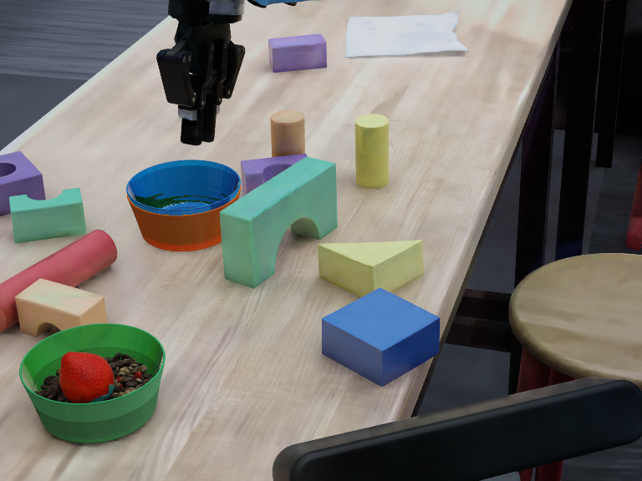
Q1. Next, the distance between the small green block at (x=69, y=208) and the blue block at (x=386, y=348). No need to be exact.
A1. 0.4 m

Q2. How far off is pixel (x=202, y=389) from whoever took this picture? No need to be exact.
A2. 1.1 m

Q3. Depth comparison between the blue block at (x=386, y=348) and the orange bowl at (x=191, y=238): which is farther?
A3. the orange bowl

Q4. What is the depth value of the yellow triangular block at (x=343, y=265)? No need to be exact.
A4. 1.2 m

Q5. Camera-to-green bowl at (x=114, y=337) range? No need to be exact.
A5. 1.1 m

